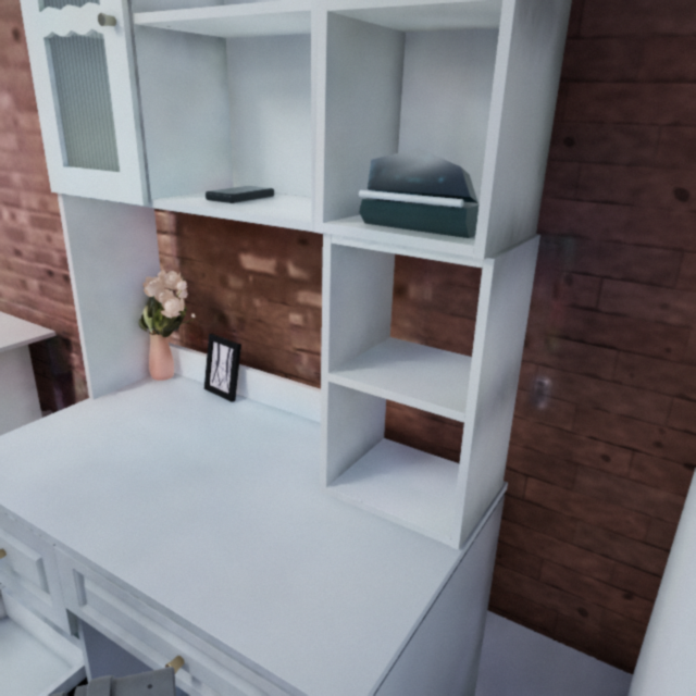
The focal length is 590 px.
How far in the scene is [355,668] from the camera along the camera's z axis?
2.590 feet

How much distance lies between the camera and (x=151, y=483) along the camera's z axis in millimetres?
1163

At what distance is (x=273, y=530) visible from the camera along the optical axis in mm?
1043

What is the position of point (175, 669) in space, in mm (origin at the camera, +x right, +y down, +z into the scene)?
(-258, 481, 883)

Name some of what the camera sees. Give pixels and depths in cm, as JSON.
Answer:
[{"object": "black case", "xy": [221, 196], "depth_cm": 112.2}, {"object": "long white drawer", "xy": [151, 629], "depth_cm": 92.8}, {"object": "pink vase", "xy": [161, 372], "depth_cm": 158.2}]

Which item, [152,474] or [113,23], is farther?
[152,474]

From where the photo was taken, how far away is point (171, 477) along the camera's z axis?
3.876ft

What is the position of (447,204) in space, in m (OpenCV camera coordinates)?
(0.141, -0.203, 0.839)

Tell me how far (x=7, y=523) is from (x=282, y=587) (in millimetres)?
571

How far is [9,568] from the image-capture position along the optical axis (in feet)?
3.90

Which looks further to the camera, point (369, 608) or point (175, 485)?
point (175, 485)

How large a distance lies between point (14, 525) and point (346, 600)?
0.65 m

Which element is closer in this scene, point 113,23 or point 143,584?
point 143,584

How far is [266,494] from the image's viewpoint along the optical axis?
3.739ft

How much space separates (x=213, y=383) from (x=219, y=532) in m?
0.56

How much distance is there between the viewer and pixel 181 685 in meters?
0.93

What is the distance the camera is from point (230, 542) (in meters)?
1.01

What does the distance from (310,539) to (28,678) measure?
726 mm
